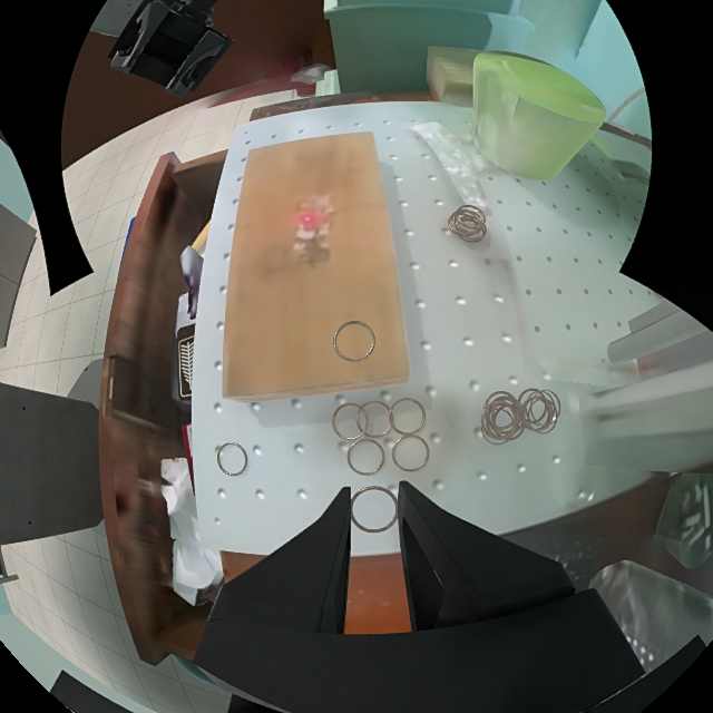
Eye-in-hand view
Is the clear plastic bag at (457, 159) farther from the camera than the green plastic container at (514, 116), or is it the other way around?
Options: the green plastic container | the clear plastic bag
the clear plastic bag
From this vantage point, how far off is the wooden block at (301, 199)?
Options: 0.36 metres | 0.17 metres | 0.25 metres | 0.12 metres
0.17 metres
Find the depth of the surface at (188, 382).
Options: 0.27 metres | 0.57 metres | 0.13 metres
0.27 metres
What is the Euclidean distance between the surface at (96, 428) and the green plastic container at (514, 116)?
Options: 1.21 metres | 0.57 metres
0.57 metres
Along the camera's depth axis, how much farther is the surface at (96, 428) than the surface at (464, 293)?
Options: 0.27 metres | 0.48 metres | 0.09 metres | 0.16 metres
0.16 metres
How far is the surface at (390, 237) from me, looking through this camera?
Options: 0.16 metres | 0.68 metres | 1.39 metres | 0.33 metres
0.16 metres
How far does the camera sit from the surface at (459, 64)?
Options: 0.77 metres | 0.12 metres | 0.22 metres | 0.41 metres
0.22 metres
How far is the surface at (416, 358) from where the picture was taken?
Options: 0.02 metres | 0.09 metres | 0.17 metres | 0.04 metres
0.17 metres
